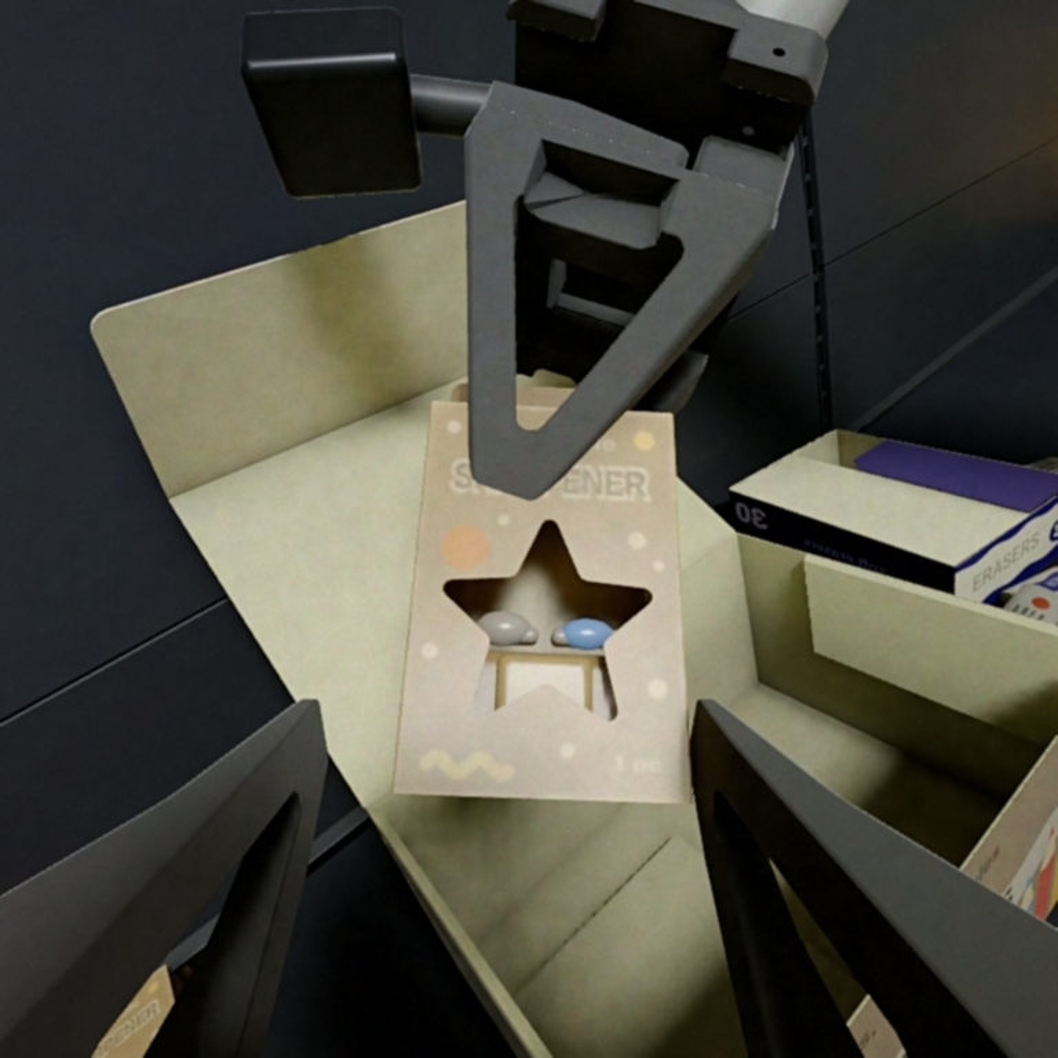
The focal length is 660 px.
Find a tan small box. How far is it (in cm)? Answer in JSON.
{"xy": [553, 591], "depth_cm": 15.5}
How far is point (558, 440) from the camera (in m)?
0.13
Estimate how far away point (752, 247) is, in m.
0.13
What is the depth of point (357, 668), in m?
0.26
